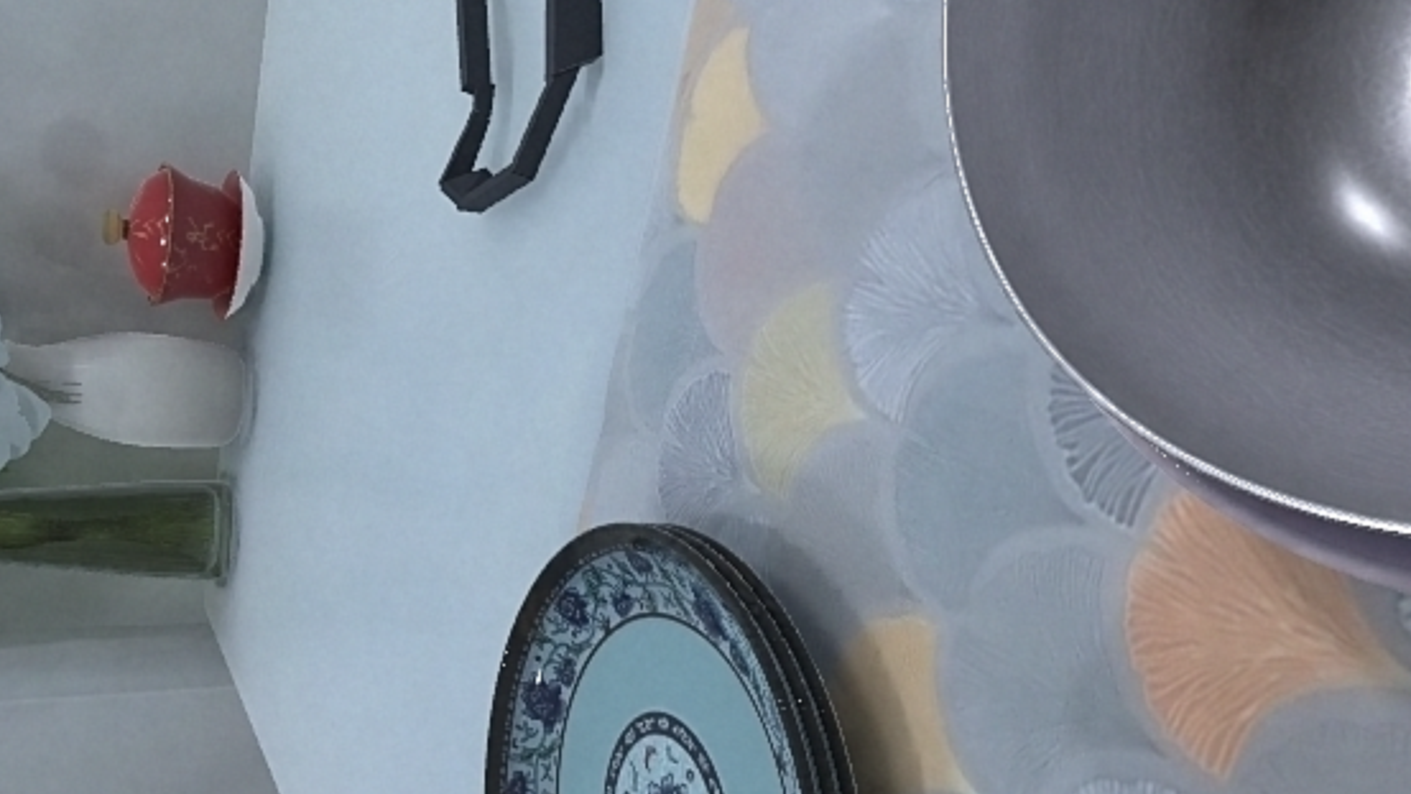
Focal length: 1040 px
1. For my lab report, what is the width of the white vase at 159,394? [inches] A rough figure will do.
About 3 inches
2. Estimate the camera's range to the red container. [inches] A rough figure will do.
About 30 inches
